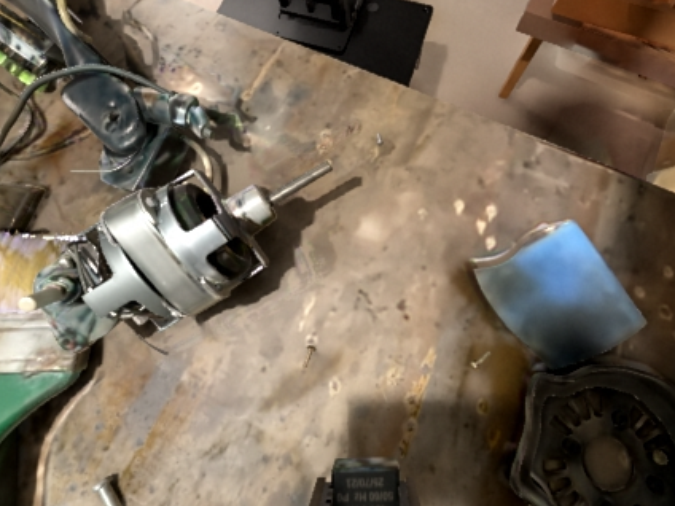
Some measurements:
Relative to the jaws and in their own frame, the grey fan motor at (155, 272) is 0.109 meters left, 0.092 meters up and 0.020 meters forward.
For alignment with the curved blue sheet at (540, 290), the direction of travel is right.
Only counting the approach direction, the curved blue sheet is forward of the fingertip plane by 0.074 meters.
